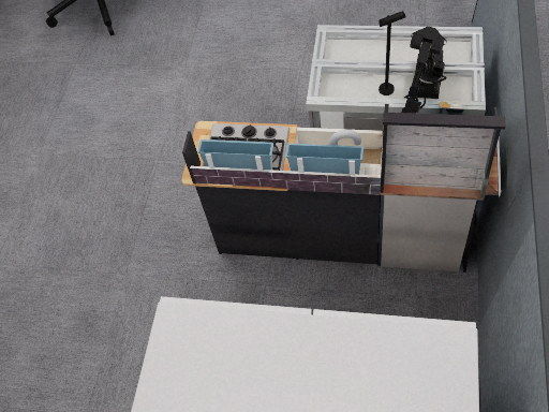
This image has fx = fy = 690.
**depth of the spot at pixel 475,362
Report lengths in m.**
1.80 meters

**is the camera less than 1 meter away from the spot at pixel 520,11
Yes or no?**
No

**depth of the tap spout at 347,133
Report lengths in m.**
2.23 meters

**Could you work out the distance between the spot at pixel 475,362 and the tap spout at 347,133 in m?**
0.82 meters

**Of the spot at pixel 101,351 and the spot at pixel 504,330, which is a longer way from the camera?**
The spot at pixel 101,351

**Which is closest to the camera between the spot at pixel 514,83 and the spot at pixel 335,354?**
The spot at pixel 335,354

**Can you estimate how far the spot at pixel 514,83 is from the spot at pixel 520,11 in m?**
0.26 meters

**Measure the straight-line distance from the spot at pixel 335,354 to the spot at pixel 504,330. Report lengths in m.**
0.67 meters

